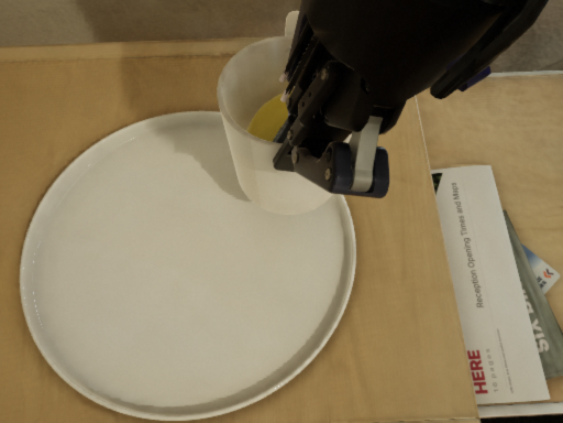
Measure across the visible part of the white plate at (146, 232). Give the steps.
Real size ≈ 26.7 cm
Edges: (51, 186), (310, 361)
Size in the image = sqrt((310 - 51)^2 + (361 - 186)^2) = 313 px
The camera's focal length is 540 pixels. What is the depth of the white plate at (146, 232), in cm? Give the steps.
Distance = focal length * real size / size in the image = 540 * 26.7 / 313 = 46.1 cm
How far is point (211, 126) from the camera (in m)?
0.505
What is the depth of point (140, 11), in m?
0.655
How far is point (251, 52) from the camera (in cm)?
36.4
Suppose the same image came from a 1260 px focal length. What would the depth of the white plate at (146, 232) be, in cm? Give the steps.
Distance = focal length * real size / size in the image = 1260 * 26.7 / 313 = 107.5 cm
